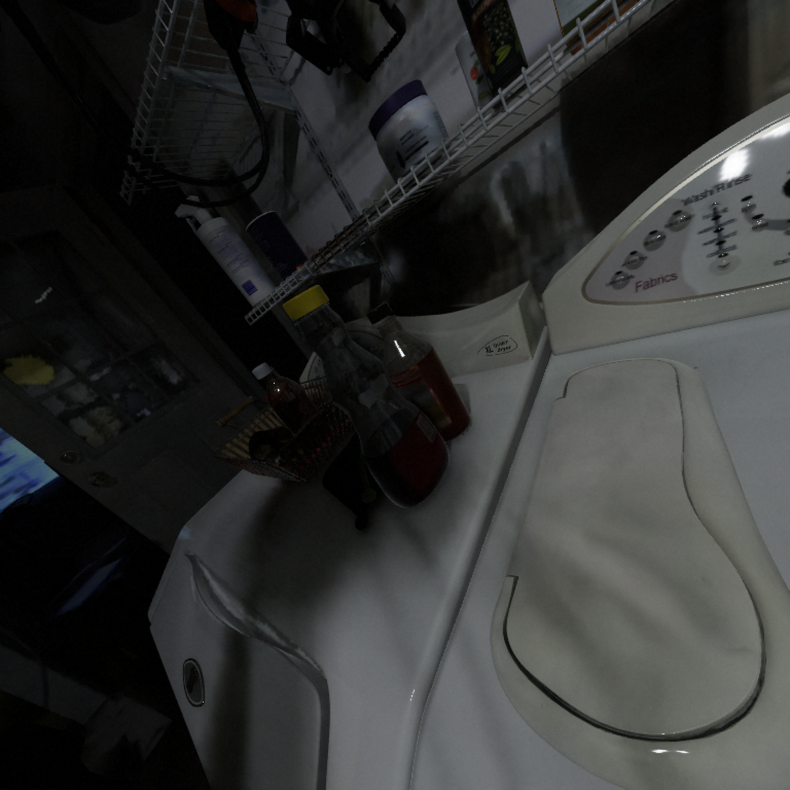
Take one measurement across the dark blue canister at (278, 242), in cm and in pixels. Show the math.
Real size ≈ 8.0 cm
Edge pixels: (263, 254), (290, 234)
Size in the image = √((290 − 263)² + (254 − 234)²) = 34 px
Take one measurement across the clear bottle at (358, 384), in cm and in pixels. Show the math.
Real size ≈ 22.1 cm
Edge pixels: (310, 311), (431, 492)
Size in the image = √((431 − 310)² + (492 − 311)²) = 218 px
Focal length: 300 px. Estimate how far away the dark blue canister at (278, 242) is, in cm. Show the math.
Depth = focal length × real size / size in the image = 300 × 8.0 / 34 = 70.6 cm
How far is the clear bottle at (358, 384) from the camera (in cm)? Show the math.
Depth = focal length × real size / size in the image = 300 × 22.1 / 218 = 30.4 cm
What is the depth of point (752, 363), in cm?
25.4
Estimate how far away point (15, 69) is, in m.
1.075
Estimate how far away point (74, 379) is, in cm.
136.7
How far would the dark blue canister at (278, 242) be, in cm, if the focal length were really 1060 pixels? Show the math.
Depth = focal length × real size / size in the image = 1060 × 8.0 / 34 = 249.4 cm
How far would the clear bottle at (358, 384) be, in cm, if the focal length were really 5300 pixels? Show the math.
Depth = focal length × real size / size in the image = 5300 × 22.1 / 218 = 537.3 cm
